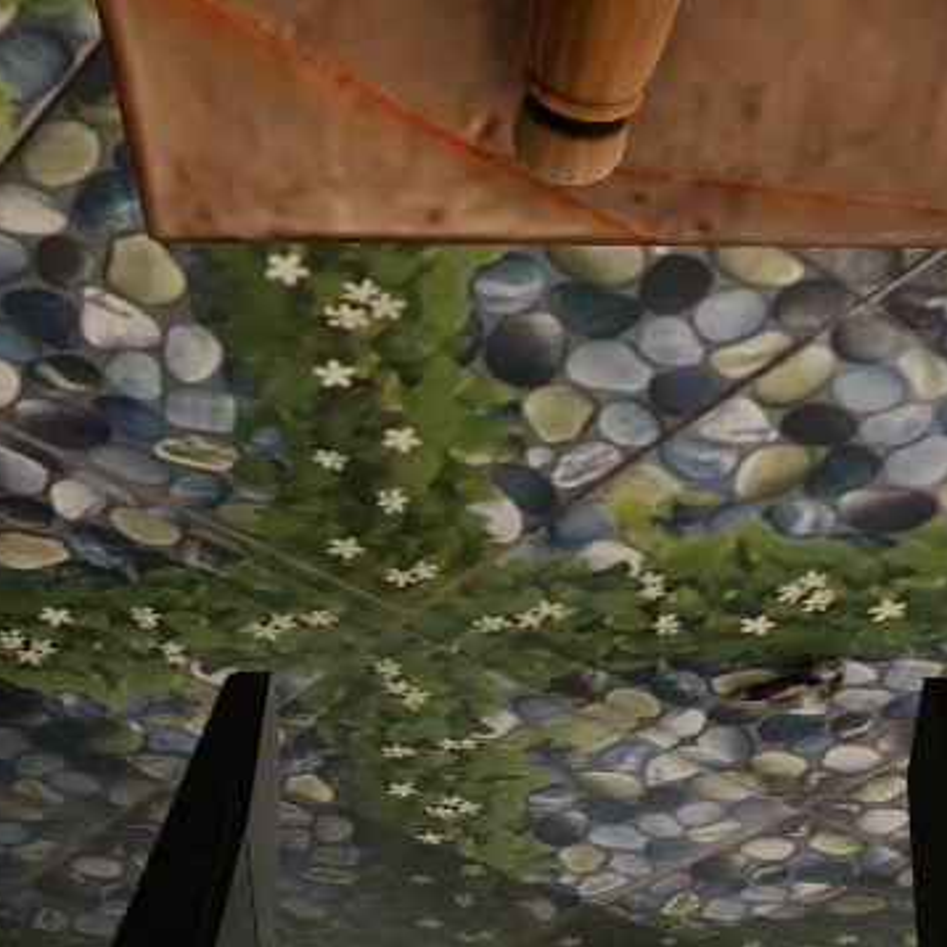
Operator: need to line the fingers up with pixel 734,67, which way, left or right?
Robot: Horizontally, pixel 734,67 is offset from the gripper to the right.
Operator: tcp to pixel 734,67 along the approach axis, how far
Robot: The axial distance from the jaws to pixel 734,67 is 6.0 inches.
